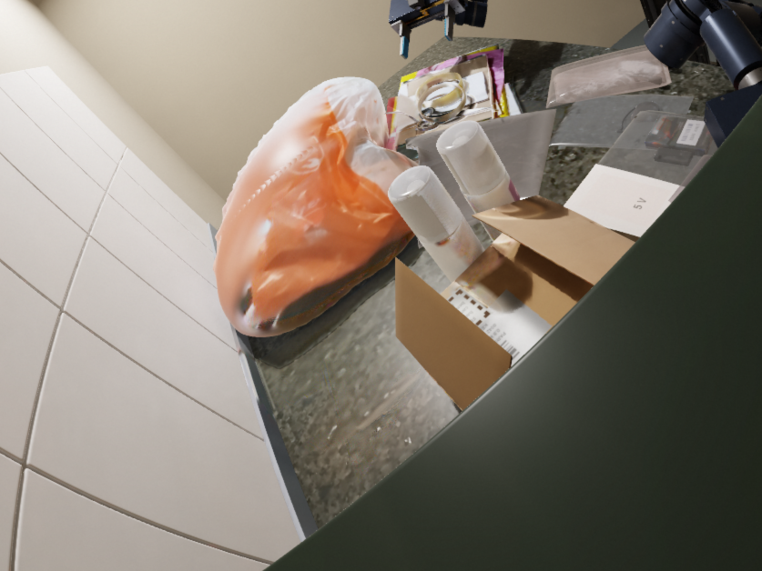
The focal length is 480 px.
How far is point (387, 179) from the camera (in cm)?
69.5
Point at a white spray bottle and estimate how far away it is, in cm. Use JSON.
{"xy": [456, 261], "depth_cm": 49.2}
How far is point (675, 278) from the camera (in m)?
0.164
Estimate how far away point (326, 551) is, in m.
0.174
